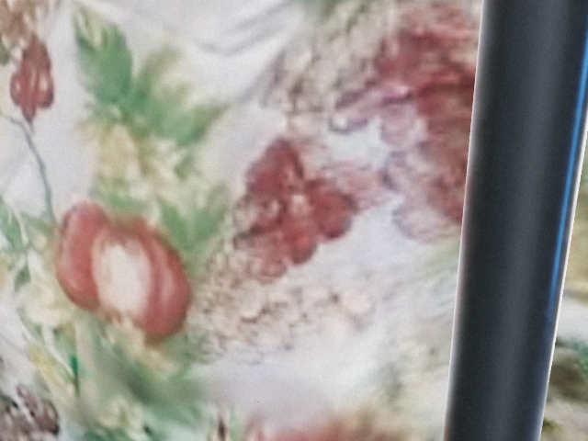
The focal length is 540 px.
(1) Work out how far the spot at (60, 357) is from the camera's viewpoint. Give it in metres.
Solution: 0.300 metres
(2) What is the depth value of the spot at (68, 259)? Give it in metres.
Solution: 0.278 metres
(3) From the spot at (60, 357), how far is the spot at (408, 301)? Give it in metres.
Solution: 0.198 metres
(4) How far is the spot at (4, 297) from me, looking through this camera? Give it in metres.
Solution: 0.324 metres
